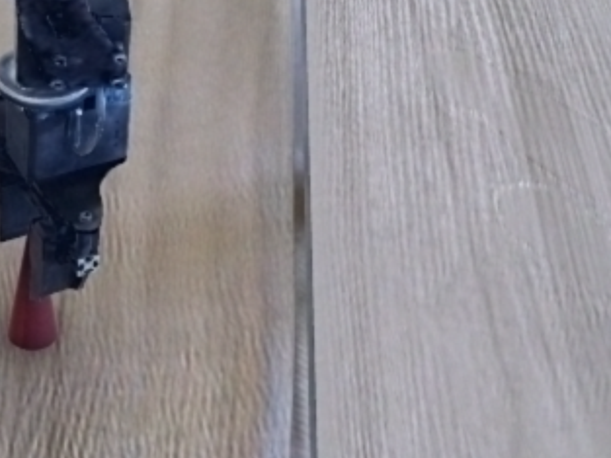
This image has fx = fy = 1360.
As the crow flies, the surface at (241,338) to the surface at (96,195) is 13.5cm.
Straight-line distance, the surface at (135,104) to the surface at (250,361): 21.5cm.
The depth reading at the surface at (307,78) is 63.7cm.
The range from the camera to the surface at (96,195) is 58.1cm.
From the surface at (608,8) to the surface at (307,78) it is 19.0cm.
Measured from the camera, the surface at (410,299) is 53.3cm away.
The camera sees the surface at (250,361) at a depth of 67.1cm.
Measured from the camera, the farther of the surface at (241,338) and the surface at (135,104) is the surface at (135,104).
